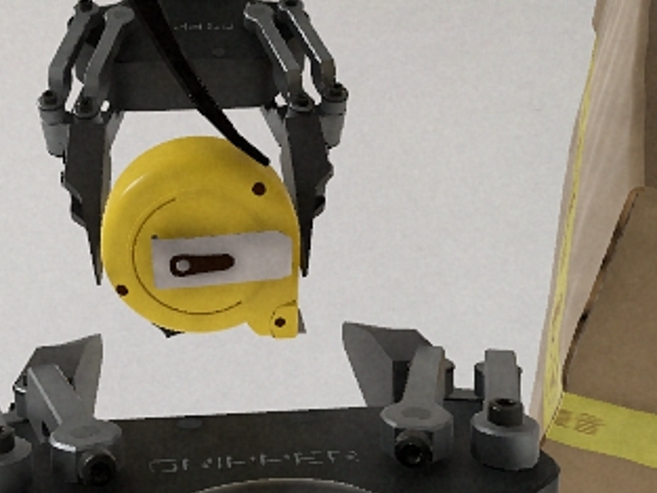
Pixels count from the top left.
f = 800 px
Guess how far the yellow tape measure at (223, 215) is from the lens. roughly 234 millimetres
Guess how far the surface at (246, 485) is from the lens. roughly 92 millimetres
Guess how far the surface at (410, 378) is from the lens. roughly 144 millimetres
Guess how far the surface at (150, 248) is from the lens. roughly 234 millimetres
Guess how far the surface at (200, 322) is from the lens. roughly 250 millimetres
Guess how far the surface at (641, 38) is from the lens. roughly 229 millimetres
